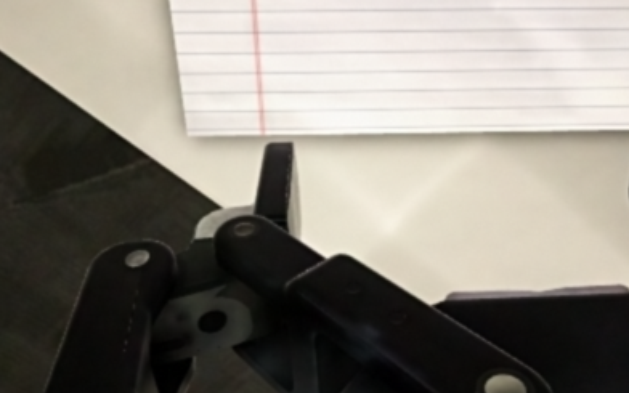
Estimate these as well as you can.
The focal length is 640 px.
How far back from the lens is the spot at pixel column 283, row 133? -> 0.283 m.
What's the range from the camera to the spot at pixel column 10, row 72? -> 1.395 m.
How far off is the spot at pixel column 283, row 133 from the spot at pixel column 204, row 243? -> 0.162 m.
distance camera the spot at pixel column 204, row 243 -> 0.126 m.
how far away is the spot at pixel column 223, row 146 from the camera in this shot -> 0.294 m.
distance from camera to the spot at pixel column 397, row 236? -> 0.318 m.
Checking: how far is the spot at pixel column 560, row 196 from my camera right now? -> 0.304 m.
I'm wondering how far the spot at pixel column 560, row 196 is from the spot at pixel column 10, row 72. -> 1.359 m.
